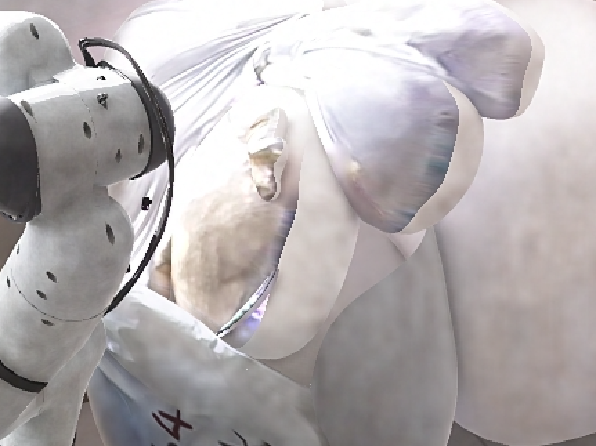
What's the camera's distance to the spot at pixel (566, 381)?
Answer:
~3.47 metres
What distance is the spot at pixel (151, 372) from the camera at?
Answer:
~3.35 metres
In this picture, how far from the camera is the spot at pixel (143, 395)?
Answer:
~3.40 metres
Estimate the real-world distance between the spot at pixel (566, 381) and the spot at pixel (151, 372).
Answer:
~0.52 metres
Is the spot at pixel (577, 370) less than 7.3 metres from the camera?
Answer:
Yes
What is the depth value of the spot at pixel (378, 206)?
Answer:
~3.26 metres
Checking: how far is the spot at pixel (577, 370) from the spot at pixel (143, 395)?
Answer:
~0.53 metres
